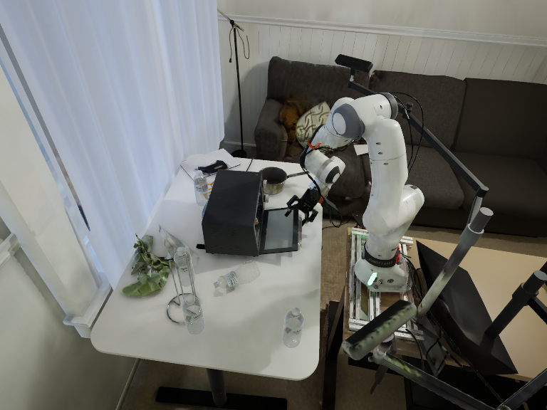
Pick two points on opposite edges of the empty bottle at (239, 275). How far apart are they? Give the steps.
Real span ~ 18.7 cm
Endpoints: (215, 288), (258, 266)
Span in pixels = sqrt((258 - 215)**2 + (288 - 266)**2) = 48 px
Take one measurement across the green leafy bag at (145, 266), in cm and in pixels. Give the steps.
Real span ~ 15.6 cm
Endpoints: (131, 263), (168, 273)
Span in pixels = sqrt((168 - 131)**2 + (273 - 263)**2) = 38 px
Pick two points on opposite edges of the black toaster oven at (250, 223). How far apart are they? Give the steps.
Real span ~ 39.3 cm
Endpoints: (248, 256), (254, 171)
Span in pixels = sqrt((254 - 248)**2 + (256 - 171)**2) = 85 px
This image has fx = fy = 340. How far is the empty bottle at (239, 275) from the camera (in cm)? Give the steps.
Depth = focal length * real span / span in pixels = 340 * 18.7 / 48 = 132.5 cm
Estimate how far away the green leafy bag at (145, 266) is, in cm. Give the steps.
Depth = focal length * real span / span in pixels = 340 * 15.6 / 38 = 139.6 cm
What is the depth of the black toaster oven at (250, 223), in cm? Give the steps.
Depth = focal length * real span / span in pixels = 340 * 39.3 / 85 = 157.2 cm
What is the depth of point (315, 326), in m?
1.251
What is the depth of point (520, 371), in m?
1.138
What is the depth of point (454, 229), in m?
2.710
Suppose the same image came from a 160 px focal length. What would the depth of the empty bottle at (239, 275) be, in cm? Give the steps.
Depth = focal length * real span / span in pixels = 160 * 18.7 / 48 = 62.3 cm
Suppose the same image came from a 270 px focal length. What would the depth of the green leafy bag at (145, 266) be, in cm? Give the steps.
Depth = focal length * real span / span in pixels = 270 * 15.6 / 38 = 110.8 cm
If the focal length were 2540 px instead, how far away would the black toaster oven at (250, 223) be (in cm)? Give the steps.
Depth = focal length * real span / span in pixels = 2540 * 39.3 / 85 = 1174.4 cm
